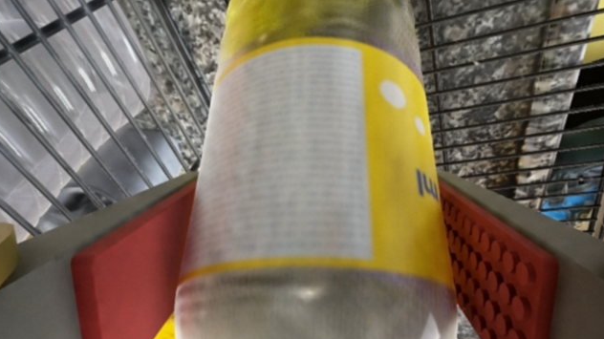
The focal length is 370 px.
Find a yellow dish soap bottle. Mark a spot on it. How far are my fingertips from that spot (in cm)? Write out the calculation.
Where the fingertips would meet: pixel (317, 210), depth: about 10.6 cm
Yellow dish soap bottle: pixel (312, 296), depth: about 5.5 cm
Ahead = object depth - fingertip depth = 5.5 - 10.6 = -5.1 cm
Right of the fingertips: about -0.1 cm
Down from the fingertips: about 0.9 cm
Distance = sqrt(ahead^2 + right^2 + down^2) = sqrt((-5.1)^2 + (-0.1)^2 + 0.9^2) = 5.2 cm
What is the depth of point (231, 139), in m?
0.07
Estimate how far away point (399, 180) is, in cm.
6.8
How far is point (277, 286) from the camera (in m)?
0.06
